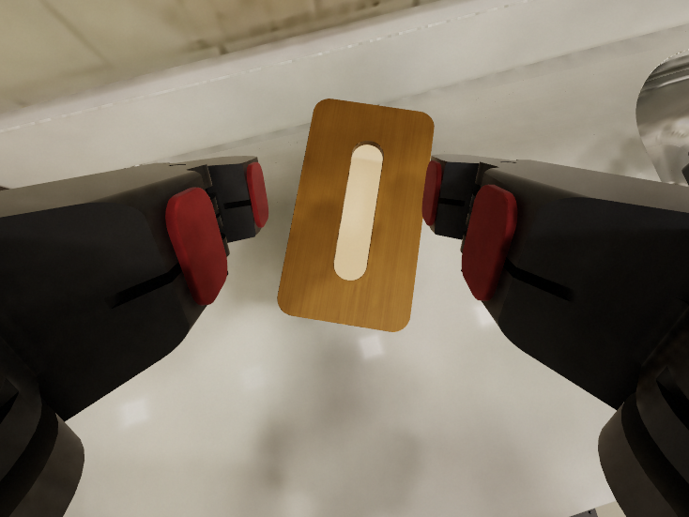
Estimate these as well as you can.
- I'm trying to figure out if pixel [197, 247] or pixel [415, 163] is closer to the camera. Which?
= pixel [197, 247]
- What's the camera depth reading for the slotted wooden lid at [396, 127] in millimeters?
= 250
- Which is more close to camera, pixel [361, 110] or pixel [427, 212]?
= pixel [427, 212]
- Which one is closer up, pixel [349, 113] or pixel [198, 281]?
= pixel [198, 281]
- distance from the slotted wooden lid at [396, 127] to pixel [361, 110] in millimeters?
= 40
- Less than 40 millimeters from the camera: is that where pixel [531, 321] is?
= Nope
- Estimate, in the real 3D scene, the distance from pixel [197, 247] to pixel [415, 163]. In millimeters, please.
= 224
